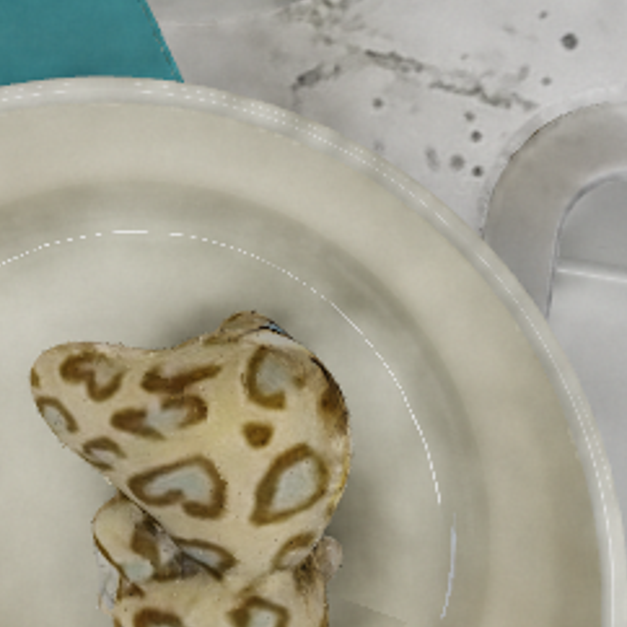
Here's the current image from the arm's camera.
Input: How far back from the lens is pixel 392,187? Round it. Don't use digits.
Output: thirteen centimetres
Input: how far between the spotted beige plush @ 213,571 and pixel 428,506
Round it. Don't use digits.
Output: five centimetres
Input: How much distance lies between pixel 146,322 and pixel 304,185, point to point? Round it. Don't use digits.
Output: five centimetres
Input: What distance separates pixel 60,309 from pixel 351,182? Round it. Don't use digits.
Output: seven centimetres
